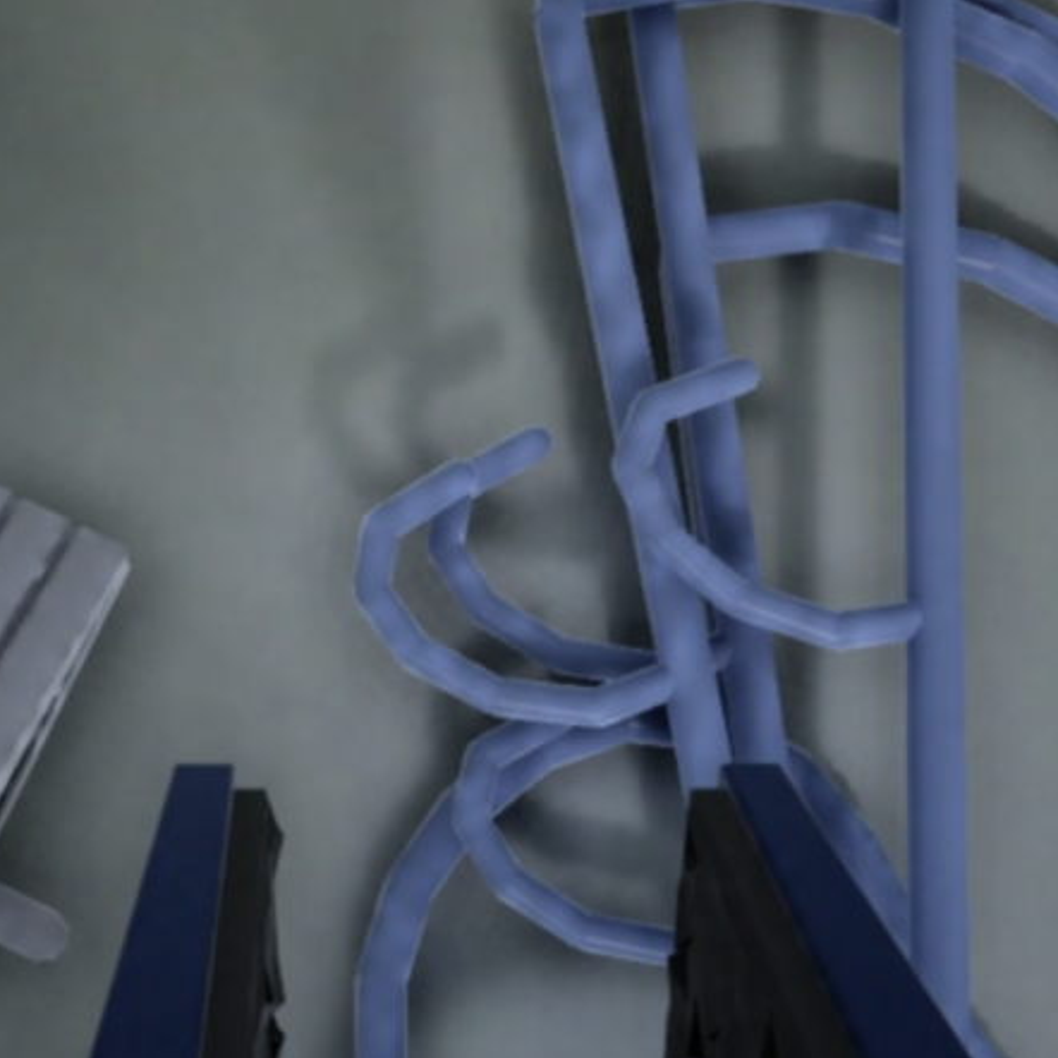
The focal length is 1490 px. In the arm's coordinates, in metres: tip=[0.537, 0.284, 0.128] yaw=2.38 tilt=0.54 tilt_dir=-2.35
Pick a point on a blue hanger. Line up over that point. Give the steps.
Blue hanger: at (439, 846)
Where the gripper would land: (408, 891)
Error right in the image ~ 0.004 m
Error up in the image ~ 0.005 m
Image right, in the arm's axes = (cos(yaw), sin(yaw)) = (cos(2.38), sin(2.38)) = (-0.724, 0.690)
Image up, in the arm's axes = (-sin(yaw), cos(yaw)) = (-0.690, -0.724)
Move = error right * image right + error up * image up = 0.004 * (-0.724, 0.690) + 0.005 * (-0.690, -0.724) = (-0.006, -0.001) m
New position = tip + move = (0.537, 0.284) + (-0.006, -0.001) = (0.531, 0.283) m
Distance to move = sqrt((-0.006)**2 + (-0.001)**2) = 0.006 m
Lined up before moving (within 0.02 m)? 0.006 < 0.02, so yes
